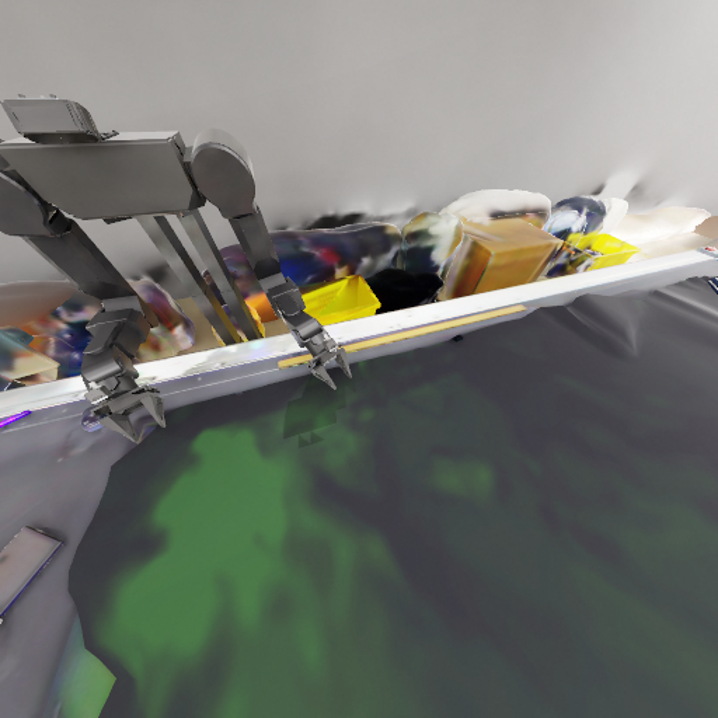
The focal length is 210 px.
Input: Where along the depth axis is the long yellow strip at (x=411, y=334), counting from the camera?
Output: 78 cm
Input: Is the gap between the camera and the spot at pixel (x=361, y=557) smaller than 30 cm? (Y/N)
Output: N
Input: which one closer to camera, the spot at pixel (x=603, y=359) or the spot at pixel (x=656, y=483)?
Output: The spot at pixel (x=656, y=483)
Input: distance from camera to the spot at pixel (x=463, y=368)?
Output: 69 cm
